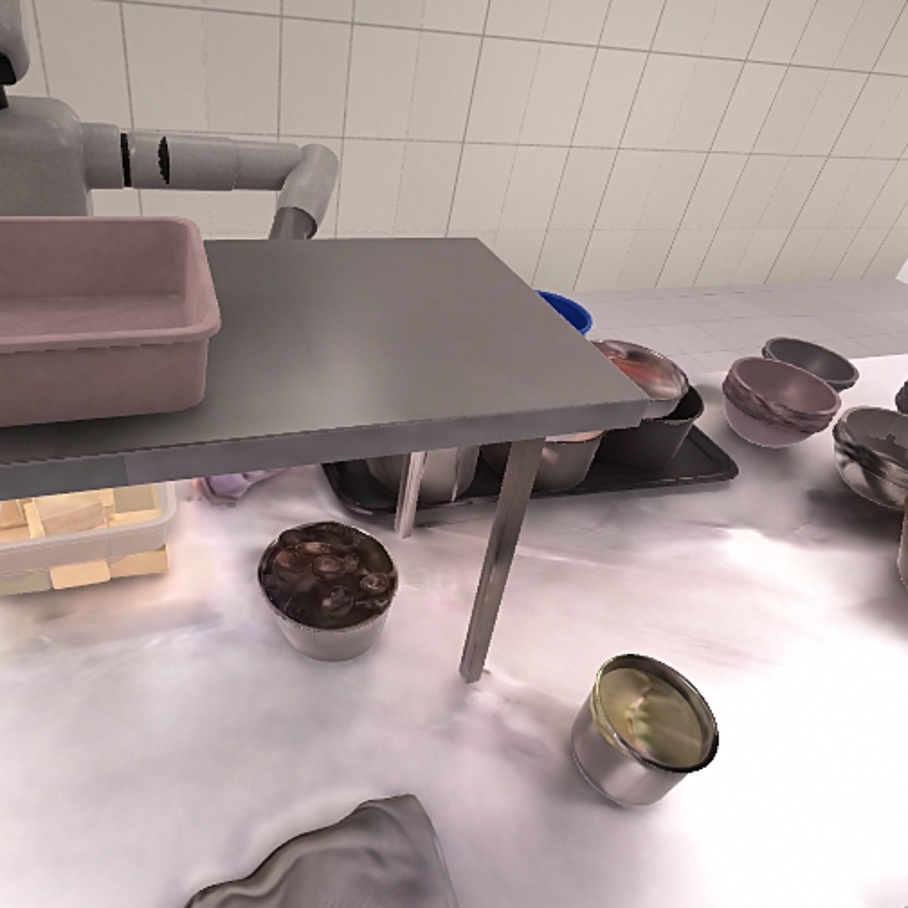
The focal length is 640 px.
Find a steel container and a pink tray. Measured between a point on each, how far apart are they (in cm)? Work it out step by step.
Steel container: pixel (629, 775), depth ≈ 66.4 cm
Pink tray: pixel (53, 325), depth ≈ 49.9 cm
Gap across the image ≈ 67.9 cm
Depth gap = 66.4 - 49.9 = 16.5 cm
Straight-line distance = sqrt(gap across the image^2 + depth gap^2) = sqrt(67.9^2 + 16.5^2) = 69.9 cm
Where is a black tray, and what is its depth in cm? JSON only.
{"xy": [692, 460], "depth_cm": 122.2}
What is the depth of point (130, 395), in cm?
40.7
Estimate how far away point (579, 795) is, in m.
0.71
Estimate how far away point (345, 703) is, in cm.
76.1
